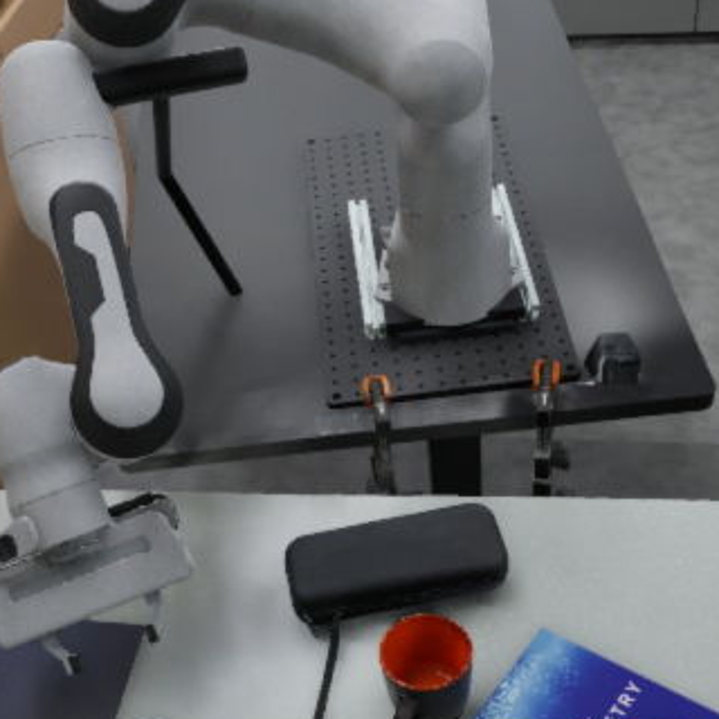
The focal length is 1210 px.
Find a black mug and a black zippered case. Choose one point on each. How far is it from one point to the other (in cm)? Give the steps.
Black mug: at (439, 675), depth ≈ 121.6 cm
Black zippered case: at (443, 565), depth ≈ 125.2 cm
Difference across the image ≈ 10.9 cm
Depth difference = 125.2 - 121.6 = 3.6 cm
Distance = √(difference across the image² + depth difference²) = √(10.9² + 3.6²) = 11.5 cm
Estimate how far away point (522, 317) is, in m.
1.480
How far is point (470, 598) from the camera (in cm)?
128.8
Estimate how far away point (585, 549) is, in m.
1.320
